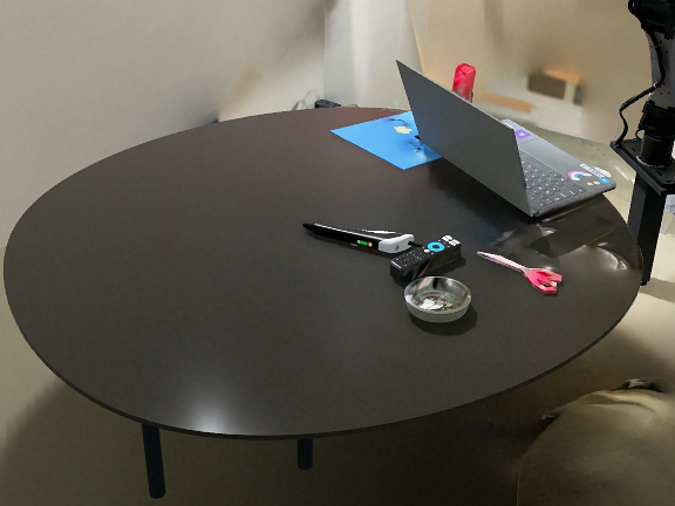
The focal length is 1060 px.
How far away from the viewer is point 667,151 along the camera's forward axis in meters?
2.130

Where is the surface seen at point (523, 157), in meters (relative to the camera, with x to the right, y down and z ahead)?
(0.361, -0.186, 2.053)

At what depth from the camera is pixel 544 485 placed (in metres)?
1.783

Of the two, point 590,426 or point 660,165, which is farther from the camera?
point 660,165

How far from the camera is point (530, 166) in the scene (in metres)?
2.021

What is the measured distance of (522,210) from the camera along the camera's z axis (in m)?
1.894

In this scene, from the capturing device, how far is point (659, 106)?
209.4 cm

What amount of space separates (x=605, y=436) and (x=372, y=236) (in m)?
0.543

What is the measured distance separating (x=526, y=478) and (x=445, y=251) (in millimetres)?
419

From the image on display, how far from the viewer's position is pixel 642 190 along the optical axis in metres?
2.200

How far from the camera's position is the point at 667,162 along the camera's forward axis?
2.146 m

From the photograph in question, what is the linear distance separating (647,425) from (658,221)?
554 millimetres

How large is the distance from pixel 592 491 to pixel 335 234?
1.993 feet

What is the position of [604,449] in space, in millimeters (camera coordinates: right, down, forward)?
(462, 340, 1825)

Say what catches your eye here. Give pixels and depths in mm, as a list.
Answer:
- black remote control (417, 265): 1711 mm
- grey laptop (518, 180): 1831 mm
- glass ashtray (448, 299): 1660 mm
- pink handled scissors (537, 275): 1720 mm

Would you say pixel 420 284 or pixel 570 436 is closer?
pixel 420 284

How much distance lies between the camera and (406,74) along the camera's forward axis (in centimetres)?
196.6

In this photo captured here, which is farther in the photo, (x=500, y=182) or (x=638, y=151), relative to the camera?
(x=638, y=151)
